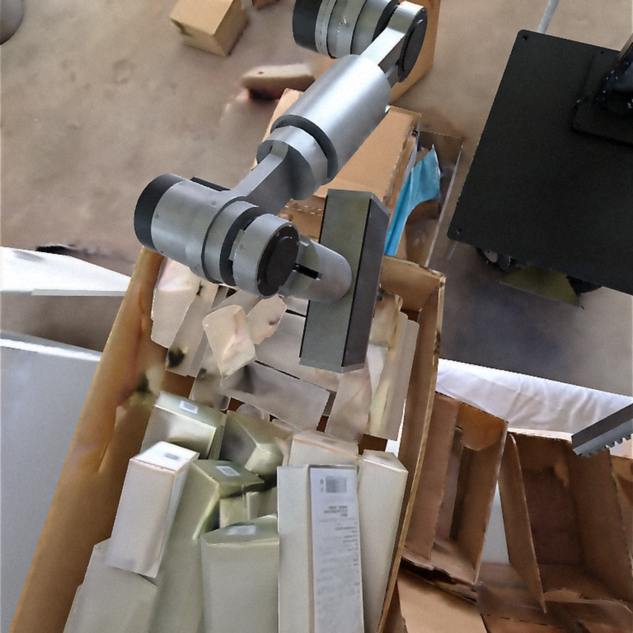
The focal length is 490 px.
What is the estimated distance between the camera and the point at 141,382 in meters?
0.608

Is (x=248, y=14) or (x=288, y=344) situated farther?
(x=248, y=14)

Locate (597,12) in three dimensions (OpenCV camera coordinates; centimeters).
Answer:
(81.1, -87.7, 141.7)

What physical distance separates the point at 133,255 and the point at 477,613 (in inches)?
51.17

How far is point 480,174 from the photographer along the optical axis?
40.41 inches

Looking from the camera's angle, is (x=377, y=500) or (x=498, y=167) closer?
(x=377, y=500)

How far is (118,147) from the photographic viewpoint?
1.547m

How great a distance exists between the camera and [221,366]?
60.9 cm

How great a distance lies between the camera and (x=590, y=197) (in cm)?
98.9

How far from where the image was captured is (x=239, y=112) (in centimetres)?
151.3

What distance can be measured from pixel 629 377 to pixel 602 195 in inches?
20.46

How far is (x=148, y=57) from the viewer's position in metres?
1.591

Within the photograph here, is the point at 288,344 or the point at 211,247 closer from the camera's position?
the point at 211,247

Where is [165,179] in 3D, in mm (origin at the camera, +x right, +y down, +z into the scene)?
(-98, -89, 317)

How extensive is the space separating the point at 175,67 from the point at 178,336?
127.4cm

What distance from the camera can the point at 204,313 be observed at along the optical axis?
2.138 feet

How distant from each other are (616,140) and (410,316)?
0.648 meters
